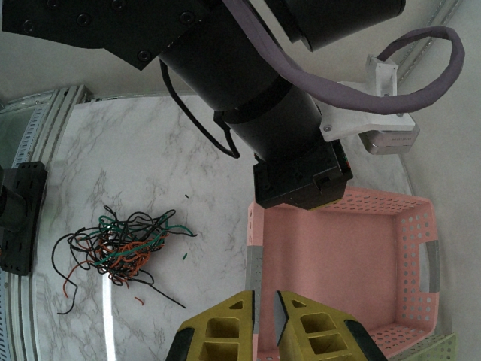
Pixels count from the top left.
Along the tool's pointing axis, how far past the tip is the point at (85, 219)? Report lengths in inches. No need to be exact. 7 inches
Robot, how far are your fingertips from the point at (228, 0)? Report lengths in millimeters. 120 millimeters
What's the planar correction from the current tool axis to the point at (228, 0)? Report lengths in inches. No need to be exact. 1 inch to the left, 5 inches up
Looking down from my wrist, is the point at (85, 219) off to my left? Yes
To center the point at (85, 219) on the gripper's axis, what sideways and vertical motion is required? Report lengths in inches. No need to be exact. 10 inches left, then 4 inches down
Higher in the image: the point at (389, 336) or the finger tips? The finger tips
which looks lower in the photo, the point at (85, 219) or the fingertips The fingertips
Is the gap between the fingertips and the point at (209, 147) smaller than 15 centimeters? No
